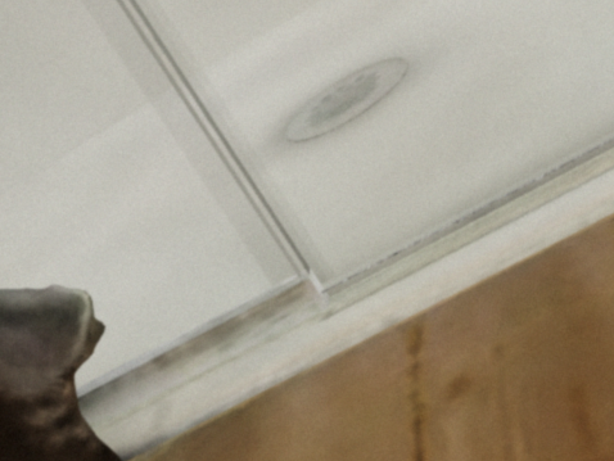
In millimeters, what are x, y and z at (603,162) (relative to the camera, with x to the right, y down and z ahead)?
(151, -34, 687)

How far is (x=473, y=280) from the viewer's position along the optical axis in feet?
2.198

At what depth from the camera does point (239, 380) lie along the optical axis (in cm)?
70.6

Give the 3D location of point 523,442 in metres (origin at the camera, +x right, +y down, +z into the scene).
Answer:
(0.087, 0.085, 0.530)

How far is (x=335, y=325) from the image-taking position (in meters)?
0.698

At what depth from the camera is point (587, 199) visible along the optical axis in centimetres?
66.1

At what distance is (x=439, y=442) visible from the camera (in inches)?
22.18

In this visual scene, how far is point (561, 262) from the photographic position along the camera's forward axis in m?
0.640

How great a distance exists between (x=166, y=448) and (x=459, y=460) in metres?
0.212

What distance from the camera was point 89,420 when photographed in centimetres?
75.1

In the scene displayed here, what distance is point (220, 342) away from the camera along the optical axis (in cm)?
72.8

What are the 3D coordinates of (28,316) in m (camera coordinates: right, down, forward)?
(-0.143, 0.044, 0.674)

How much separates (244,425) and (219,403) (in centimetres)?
3.2

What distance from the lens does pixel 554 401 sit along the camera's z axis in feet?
1.783
